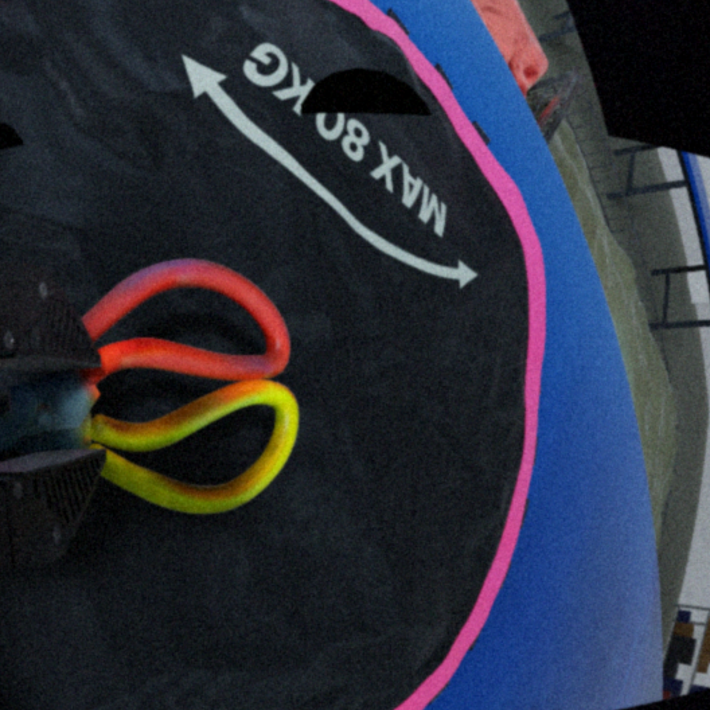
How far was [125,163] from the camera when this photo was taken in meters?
0.292

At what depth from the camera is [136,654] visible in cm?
26.3

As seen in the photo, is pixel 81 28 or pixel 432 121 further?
pixel 432 121

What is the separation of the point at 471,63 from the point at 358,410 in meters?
0.512

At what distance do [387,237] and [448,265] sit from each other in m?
0.092

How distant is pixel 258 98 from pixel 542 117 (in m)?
1.234

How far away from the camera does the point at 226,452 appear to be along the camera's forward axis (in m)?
0.331

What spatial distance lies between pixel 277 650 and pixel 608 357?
83.4 centimetres

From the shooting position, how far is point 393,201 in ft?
1.521

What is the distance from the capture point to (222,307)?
331 millimetres

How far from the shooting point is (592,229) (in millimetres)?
1783

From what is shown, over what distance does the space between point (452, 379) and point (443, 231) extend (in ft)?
0.458

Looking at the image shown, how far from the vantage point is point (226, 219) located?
0.340 m

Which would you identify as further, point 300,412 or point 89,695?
point 300,412

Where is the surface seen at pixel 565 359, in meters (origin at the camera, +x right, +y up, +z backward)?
(0.309, -0.001, -0.778)

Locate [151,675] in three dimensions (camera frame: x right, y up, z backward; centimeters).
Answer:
(-11.3, -18.6, -26.7)

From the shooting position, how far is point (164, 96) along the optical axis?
306mm

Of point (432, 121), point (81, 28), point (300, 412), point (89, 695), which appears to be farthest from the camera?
point (432, 121)

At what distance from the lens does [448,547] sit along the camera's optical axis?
1.654ft

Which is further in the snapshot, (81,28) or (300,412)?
(300,412)

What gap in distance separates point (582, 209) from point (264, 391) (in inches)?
71.19

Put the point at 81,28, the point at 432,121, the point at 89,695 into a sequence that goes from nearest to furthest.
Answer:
the point at 89,695 → the point at 81,28 → the point at 432,121

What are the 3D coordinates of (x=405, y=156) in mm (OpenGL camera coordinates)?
(50, 180, -487)
